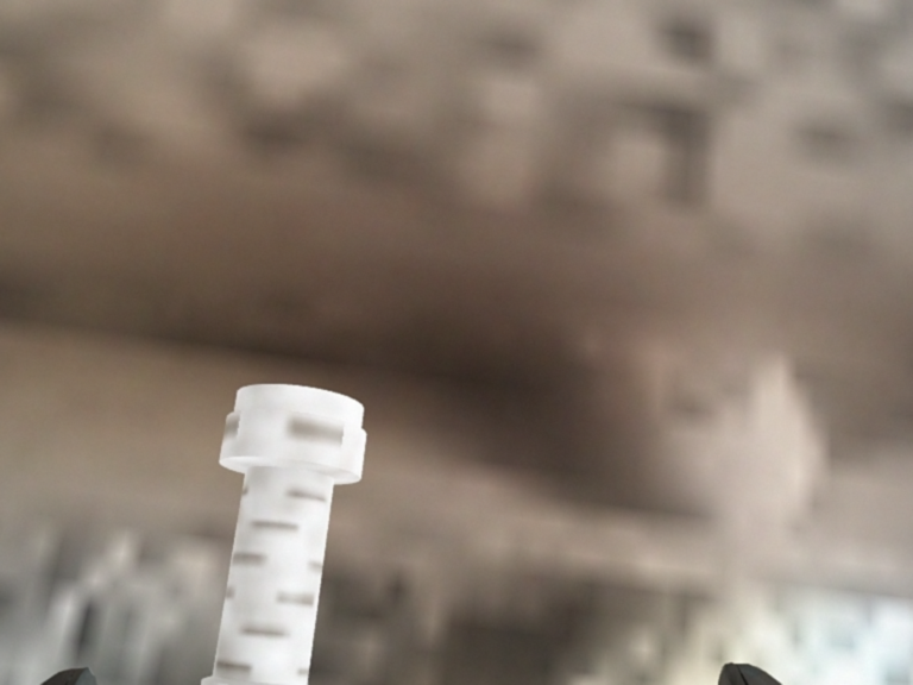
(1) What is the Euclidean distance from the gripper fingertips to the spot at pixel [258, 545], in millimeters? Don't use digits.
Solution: thirty-one millimetres
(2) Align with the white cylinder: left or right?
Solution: left
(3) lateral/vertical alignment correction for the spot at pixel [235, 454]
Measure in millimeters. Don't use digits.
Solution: left: twenty-one millimetres, up: fourteen millimetres
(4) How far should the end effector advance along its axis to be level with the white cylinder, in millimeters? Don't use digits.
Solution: thirty-two millimetres
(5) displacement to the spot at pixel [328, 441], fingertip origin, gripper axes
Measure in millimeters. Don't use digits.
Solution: left: ten millimetres, up: fifteen millimetres, forward: thirty-two millimetres
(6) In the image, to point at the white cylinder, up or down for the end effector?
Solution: up
